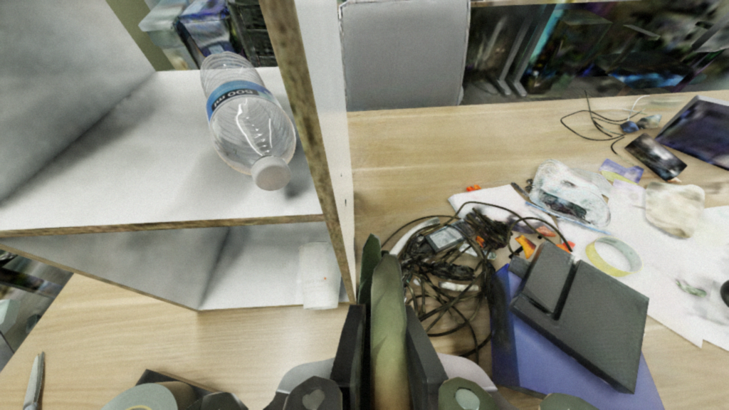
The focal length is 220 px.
<question>Tell me how far into the scene the scissors seen at column 35, row 393 sits, measured from the camera. Answer in a sentence.</question>
<answer>It's about 35 cm away.</answer>
<question>How far from the camera would you say the dark grey flat block seen at column 611, row 324 is? Tell me briefly.</question>
<answer>31 cm.</answer>
<question>What is the depth value of the clear plastic bottle seen at column 245, row 112? Tell me briefly.</question>
<answer>Approximately 16 cm.</answer>
<question>Tell me how far into the scene the point at column 269, row 8 sits, measured from the camera. Tell me briefly.</question>
<answer>8 cm from the camera.</answer>
<question>Please tell me the depth of the point at column 92, row 30 as seen from the camera. Tell me briefly.</question>
<answer>About 27 cm.</answer>
<question>Is it the case that the point at column 596, row 213 lies farther from the camera than the point at column 114, row 150?</question>
<answer>Yep</answer>
<question>In this picture, how far from the camera is the point at column 658, row 302? Tell me briefly.</question>
<answer>42 cm or so.</answer>
<question>Kindly provide the distance between the point at column 658, row 302 and the point at column 673, row 322. Tell me briefly.</question>
<answer>roughly 3 cm</answer>
